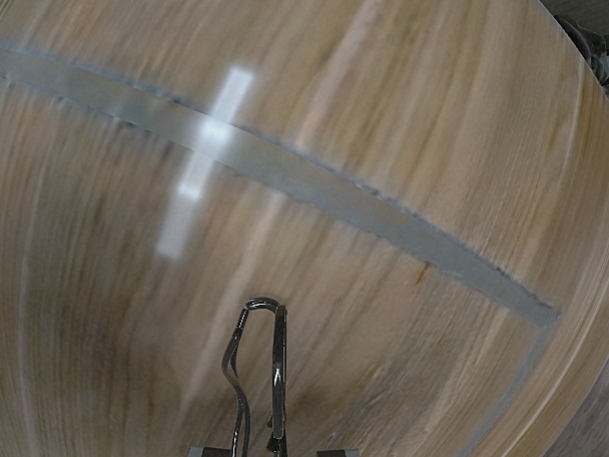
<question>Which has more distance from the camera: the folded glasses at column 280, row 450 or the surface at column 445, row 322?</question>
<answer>The surface at column 445, row 322.</answer>
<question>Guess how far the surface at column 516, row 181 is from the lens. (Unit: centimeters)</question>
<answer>Around 15cm.</answer>
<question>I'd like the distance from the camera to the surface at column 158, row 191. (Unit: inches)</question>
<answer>Around 5in.</answer>
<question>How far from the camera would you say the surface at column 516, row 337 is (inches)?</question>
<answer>Around 7in.</answer>
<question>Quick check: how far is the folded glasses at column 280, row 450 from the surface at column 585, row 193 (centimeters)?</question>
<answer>Around 28cm.</answer>
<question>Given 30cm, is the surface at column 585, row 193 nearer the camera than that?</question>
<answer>Yes.</answer>
